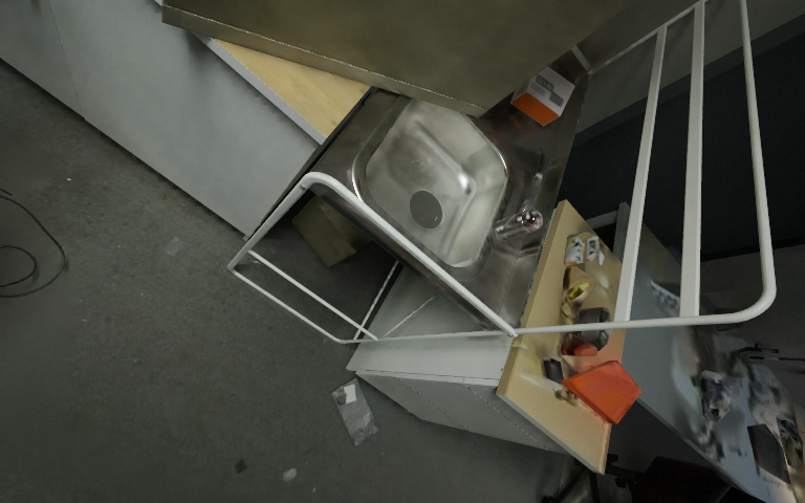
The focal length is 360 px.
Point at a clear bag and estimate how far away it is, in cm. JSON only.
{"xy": [350, 403], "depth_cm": 152.7}
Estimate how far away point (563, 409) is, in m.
0.90
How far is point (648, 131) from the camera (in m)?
0.87
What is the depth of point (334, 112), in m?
0.73
